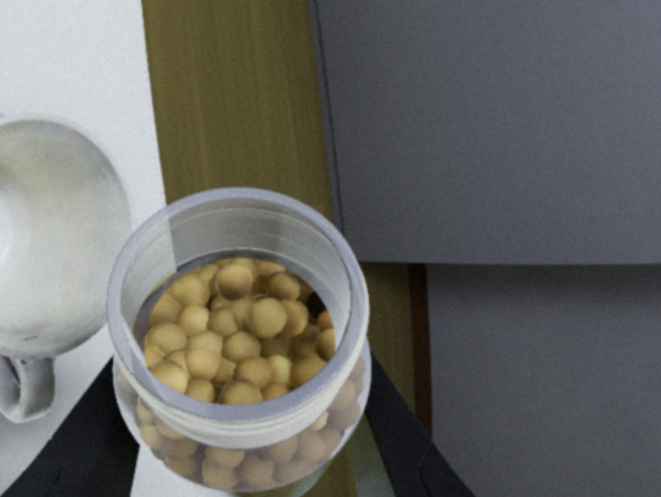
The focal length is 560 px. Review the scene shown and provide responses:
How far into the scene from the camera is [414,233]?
1704mm

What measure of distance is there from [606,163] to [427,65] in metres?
0.579

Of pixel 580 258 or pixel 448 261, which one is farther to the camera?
pixel 448 261

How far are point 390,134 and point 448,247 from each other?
1.249ft

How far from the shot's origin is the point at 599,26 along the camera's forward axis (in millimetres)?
1273

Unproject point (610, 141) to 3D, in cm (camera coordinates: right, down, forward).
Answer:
(74.1, -25.5, 134.0)

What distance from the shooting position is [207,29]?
1.320 metres

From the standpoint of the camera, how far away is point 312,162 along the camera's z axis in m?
1.739

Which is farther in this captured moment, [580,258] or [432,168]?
[432,168]

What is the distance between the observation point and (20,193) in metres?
0.211

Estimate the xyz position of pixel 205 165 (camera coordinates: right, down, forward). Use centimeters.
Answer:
(-30.5, -20.2, 133.8)

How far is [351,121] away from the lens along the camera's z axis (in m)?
1.721

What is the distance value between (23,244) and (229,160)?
1.226m

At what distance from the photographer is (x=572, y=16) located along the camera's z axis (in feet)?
4.270

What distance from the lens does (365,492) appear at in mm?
114

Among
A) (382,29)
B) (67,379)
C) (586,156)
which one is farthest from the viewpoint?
(382,29)

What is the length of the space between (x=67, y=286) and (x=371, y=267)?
1.920 metres
